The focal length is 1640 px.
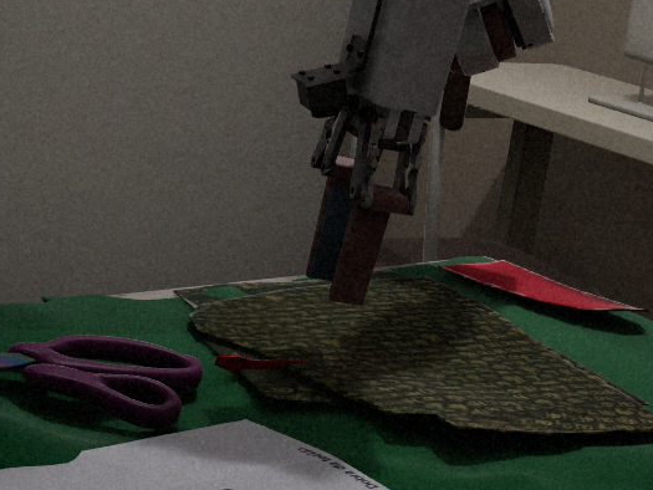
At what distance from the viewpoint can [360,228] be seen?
0.958 meters

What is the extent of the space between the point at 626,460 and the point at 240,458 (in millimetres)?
236

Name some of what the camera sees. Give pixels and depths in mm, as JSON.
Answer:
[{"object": "olive green patterned fabric", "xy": [519, 382], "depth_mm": 1014}, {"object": "small red strip", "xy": [224, 361], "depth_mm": 959}, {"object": "purple handled scissors", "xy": [37, 365], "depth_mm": 874}]

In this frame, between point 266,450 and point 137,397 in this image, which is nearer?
point 266,450

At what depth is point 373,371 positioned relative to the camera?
0.990 m

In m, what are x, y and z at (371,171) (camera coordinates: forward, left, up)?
(0.936, -0.026, 0.042)

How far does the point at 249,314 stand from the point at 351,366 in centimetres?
10.3

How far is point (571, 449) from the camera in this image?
928 millimetres

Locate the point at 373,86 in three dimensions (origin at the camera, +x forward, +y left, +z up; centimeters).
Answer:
(93.3, -2.7, 9.0)

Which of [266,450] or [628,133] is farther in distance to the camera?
[628,133]

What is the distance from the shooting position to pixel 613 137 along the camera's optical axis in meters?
2.585

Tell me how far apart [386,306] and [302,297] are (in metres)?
0.058

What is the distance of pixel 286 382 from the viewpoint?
0.955 meters

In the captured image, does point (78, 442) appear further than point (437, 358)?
No

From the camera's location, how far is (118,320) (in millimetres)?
1027

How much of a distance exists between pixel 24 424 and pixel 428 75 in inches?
11.93

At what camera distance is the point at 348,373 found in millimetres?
975

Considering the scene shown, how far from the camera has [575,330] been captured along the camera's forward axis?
1.171 metres
